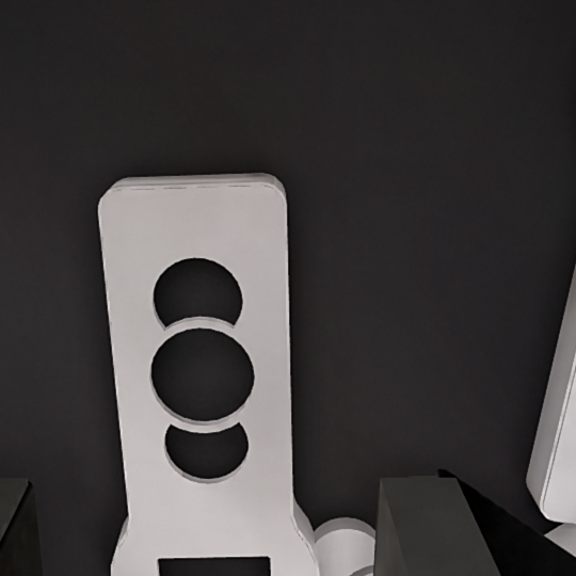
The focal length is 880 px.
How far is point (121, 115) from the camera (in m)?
0.088
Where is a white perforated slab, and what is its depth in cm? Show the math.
Pixel: (155, 220)
Edge pixels: (119, 425), (291, 419)
Apparent size = sqrt((291 - 119)^2 + (425 - 419)^2) = 172 px
True size: about 1.8 cm
Depth = focal length * true size / apparent size = 880 * 1.8 / 172 = 9.2 cm
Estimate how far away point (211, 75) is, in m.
0.087
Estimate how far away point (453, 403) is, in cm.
9.9
